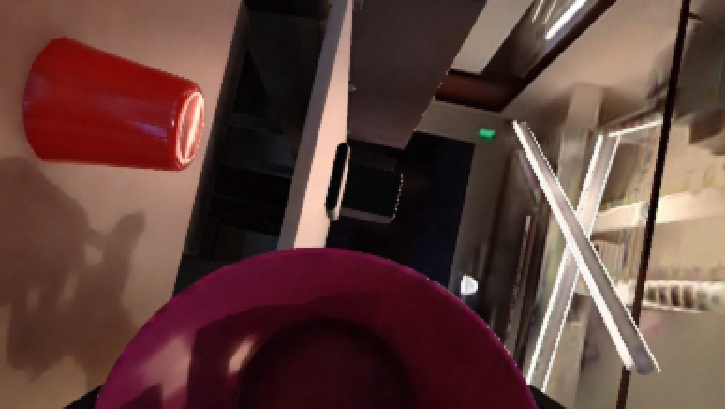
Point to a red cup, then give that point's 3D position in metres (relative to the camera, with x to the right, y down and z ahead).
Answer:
(147, 121), at (-0.120, -0.046, 0.302)

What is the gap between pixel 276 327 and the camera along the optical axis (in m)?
0.16

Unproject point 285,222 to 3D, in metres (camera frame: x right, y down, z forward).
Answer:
(-0.137, 0.032, 0.974)

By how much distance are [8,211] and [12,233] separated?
15 millimetres

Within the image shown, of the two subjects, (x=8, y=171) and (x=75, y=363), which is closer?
(x=8, y=171)

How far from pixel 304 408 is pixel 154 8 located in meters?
0.38

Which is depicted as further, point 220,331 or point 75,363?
point 75,363

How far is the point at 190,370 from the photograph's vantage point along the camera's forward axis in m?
0.12

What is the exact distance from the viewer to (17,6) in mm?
274

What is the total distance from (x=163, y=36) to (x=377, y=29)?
1013 millimetres

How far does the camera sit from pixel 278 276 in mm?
106

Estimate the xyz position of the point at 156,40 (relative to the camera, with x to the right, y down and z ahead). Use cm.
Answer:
(-17.2, -13.6, 45.5)

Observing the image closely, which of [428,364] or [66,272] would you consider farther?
[66,272]

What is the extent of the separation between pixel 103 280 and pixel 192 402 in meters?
0.36

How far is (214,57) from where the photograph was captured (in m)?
0.63

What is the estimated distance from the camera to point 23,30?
0.28 m

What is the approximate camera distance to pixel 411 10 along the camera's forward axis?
128.7 centimetres

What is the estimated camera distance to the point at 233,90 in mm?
1296
